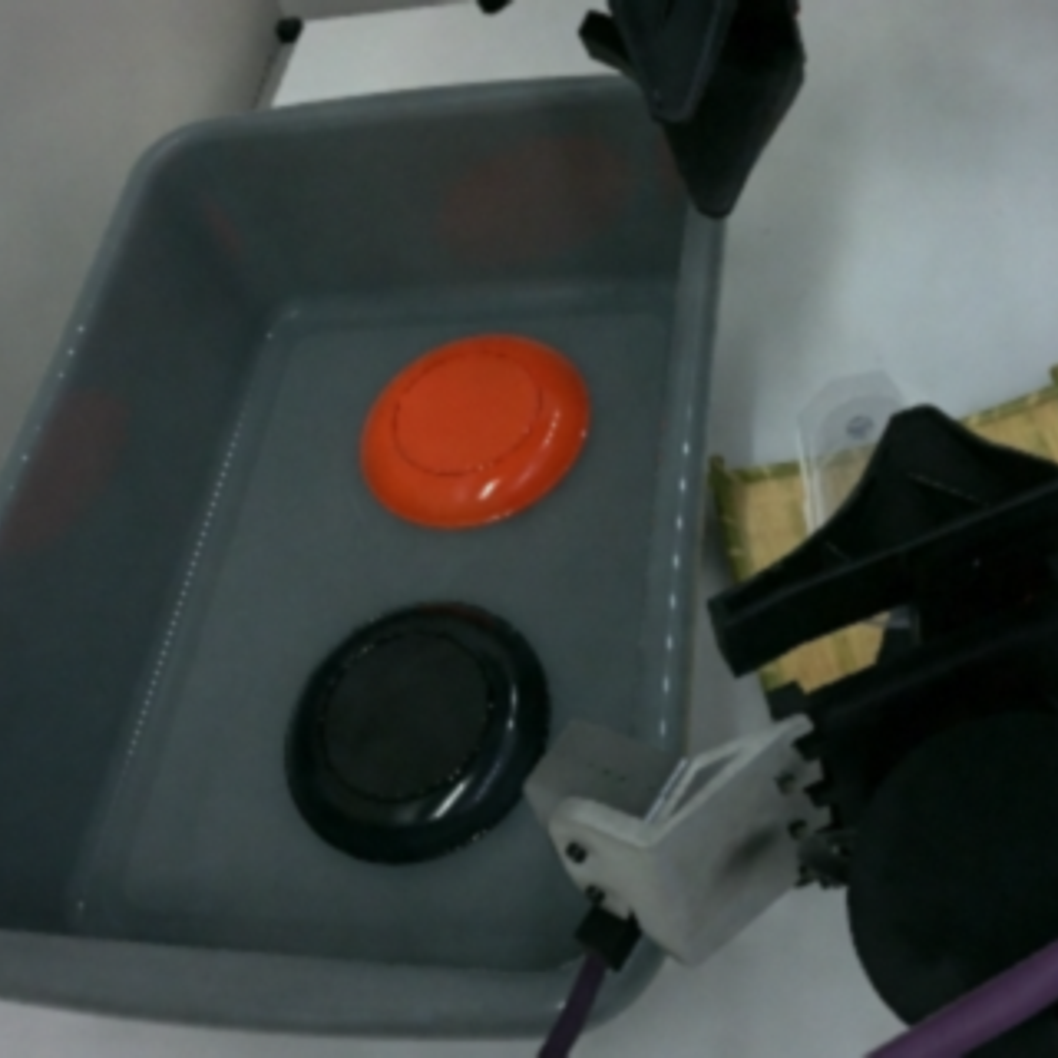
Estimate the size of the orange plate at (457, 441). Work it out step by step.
Actual size ≈ 15.3 cm
Edge pixels: (367, 485), (581, 377)
Size in pixels = sqrt((581 - 367)^2 + (485 - 377)^2) = 240 px
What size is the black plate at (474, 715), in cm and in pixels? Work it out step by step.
Actual size ≈ 15.1 cm
Edge pixels: (317, 833), (519, 631)
Size in pixels = sqrt((519 - 317)^2 + (833 - 631)^2) = 286 px
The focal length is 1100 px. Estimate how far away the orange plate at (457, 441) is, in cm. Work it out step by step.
Distance = focal length * actual size / size in pixels = 1100 * 15.3 / 240 = 70.1 cm
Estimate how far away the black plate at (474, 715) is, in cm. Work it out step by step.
Distance = focal length * actual size / size in pixels = 1100 * 15.1 / 286 = 58.1 cm
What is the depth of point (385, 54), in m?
0.96
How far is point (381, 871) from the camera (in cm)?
57.1
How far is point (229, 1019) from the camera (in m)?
0.40
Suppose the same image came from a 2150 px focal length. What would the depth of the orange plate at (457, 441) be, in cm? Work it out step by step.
Distance = focal length * actual size / size in pixels = 2150 * 15.3 / 240 = 137.1 cm
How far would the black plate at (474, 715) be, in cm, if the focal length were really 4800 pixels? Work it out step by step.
Distance = focal length * actual size / size in pixels = 4800 * 15.1 / 286 = 253.4 cm
